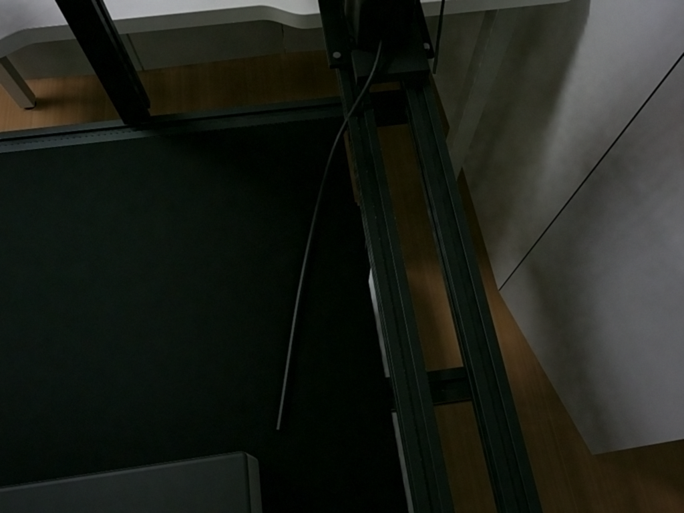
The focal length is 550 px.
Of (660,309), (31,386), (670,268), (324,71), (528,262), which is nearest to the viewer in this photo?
(31,386)

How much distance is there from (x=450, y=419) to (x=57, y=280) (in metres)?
0.89

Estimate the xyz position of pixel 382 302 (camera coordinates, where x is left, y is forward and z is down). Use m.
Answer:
(-0.039, 0.529, 0.044)

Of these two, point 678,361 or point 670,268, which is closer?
point 670,268

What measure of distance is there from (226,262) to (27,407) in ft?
0.74

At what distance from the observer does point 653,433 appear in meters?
0.93

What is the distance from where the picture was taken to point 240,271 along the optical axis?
1.857 ft

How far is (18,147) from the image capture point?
63.1cm

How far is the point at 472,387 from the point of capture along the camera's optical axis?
1.697 ft

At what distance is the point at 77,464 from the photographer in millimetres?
490

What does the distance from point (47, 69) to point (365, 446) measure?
1.49 metres

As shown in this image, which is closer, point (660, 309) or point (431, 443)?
point (431, 443)

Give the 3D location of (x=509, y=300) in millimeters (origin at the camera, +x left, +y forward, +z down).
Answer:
(-386, 1276, 102)

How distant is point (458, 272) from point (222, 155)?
0.29 meters

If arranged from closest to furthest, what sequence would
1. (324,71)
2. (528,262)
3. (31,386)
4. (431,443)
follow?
(431,443) < (31,386) < (528,262) < (324,71)

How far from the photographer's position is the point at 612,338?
94.5cm

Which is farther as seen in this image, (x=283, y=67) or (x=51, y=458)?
(x=283, y=67)

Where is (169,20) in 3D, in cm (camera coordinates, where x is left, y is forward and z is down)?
(22.7, 73.2, -31.2)

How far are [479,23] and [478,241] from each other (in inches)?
19.64

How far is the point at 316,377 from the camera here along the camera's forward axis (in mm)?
524

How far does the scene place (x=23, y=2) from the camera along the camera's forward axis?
729 mm

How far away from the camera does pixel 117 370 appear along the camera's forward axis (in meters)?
0.52

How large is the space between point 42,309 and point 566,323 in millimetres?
903
